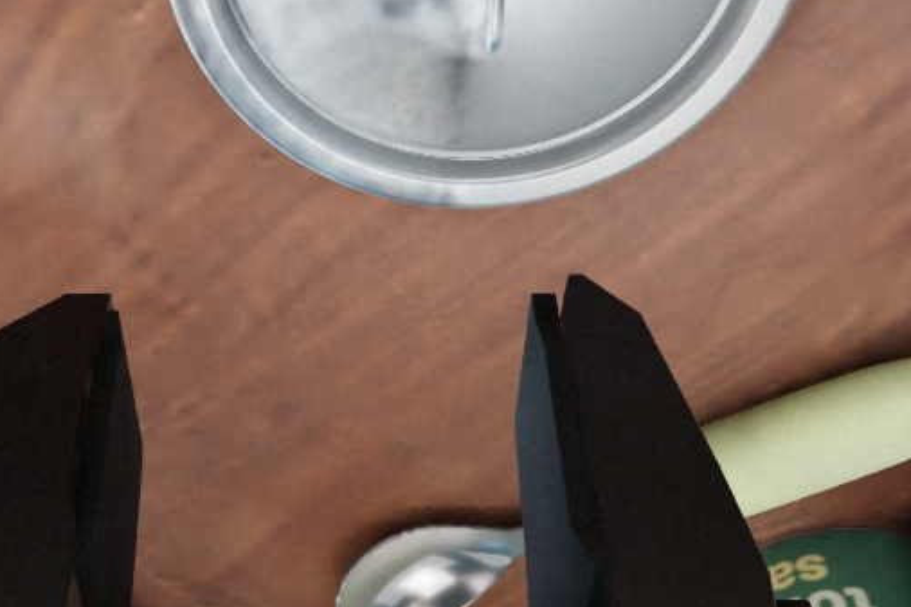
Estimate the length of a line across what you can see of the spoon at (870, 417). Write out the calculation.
Real size ~ 2.0 cm
Edge pixels: (854, 371), (888, 466)
Size in pixels = sqrt((888 - 854)**2 + (466 - 371)**2) = 101 px
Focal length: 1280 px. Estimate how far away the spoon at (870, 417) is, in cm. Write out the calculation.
Distance = focal length * real size / size in pixels = 1280 * 2.0 / 101 = 25.3 cm
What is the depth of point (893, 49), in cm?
20.6
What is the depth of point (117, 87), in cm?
21.5
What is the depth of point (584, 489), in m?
0.115
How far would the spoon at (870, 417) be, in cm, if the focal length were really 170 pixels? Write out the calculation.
Distance = focal length * real size / size in pixels = 170 * 2.0 / 101 = 3.4 cm
